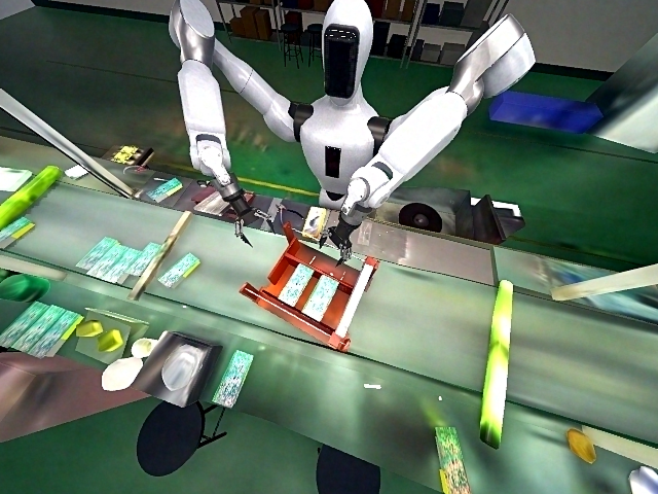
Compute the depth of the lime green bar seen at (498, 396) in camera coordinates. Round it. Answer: ~67 centimeters.
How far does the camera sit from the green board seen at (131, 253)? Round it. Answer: ~92 centimeters.
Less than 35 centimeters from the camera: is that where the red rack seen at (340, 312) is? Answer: No.
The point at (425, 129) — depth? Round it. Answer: ~42 centimeters.
